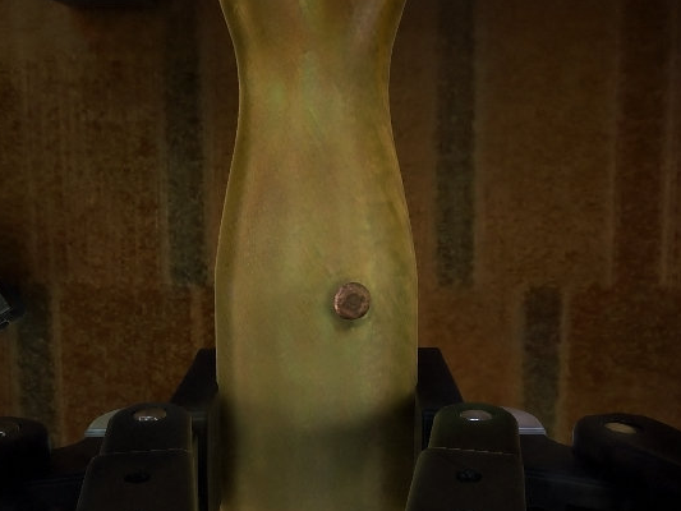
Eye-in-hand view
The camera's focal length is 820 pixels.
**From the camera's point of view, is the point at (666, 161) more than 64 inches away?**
no

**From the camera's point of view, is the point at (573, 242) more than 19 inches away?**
yes

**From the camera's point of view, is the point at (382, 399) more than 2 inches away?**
yes

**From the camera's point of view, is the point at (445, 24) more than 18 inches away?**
yes

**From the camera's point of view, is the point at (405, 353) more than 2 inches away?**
yes

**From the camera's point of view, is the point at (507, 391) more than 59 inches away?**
no

